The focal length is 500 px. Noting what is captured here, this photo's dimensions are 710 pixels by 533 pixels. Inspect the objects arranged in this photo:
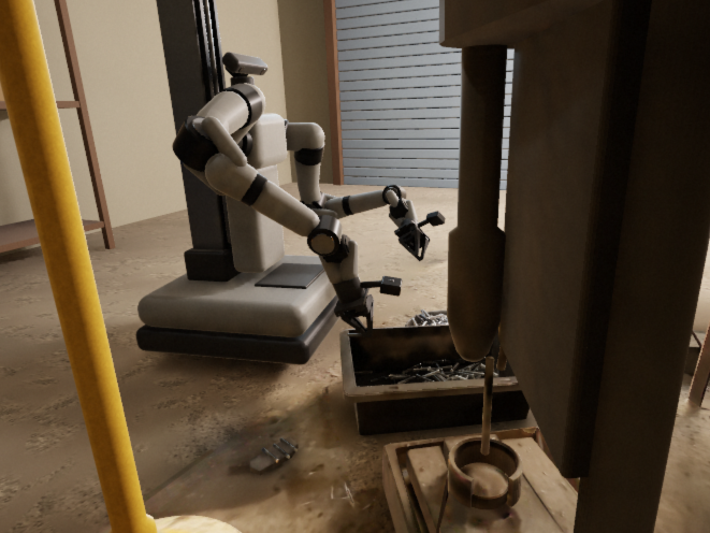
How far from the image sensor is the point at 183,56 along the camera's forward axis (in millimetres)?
1276

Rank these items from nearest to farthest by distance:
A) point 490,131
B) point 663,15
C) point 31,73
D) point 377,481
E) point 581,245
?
point 663,15
point 581,245
point 31,73
point 490,131
point 377,481

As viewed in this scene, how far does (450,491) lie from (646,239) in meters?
0.545

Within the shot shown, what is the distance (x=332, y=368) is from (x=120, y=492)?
2.539 ft

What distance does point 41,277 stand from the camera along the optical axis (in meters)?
2.222

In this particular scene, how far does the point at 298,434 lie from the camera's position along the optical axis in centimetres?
106.2

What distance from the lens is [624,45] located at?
0.344 m

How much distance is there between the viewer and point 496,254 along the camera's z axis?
66.7cm

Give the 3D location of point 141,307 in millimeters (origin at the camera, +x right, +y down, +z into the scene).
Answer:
(-555, 108, 1317)

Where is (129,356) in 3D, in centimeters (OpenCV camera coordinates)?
(-64.8, 25.9, 145.4)

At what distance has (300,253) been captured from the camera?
243.8 cm

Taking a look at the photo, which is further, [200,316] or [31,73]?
[200,316]

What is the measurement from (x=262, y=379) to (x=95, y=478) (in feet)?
1.422

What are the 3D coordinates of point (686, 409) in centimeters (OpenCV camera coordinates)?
(73.2, 31.7, 107.9)

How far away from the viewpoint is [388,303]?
1.759 m

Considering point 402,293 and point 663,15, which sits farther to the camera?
point 402,293

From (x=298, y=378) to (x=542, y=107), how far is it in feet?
3.162

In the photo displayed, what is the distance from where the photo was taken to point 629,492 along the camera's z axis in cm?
42.6

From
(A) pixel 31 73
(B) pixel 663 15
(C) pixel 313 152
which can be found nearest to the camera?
(B) pixel 663 15

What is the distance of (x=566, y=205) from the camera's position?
43.7cm

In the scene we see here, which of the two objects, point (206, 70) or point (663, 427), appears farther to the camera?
point (206, 70)

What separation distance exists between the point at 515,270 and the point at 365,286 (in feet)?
1.450

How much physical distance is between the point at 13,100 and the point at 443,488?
738mm
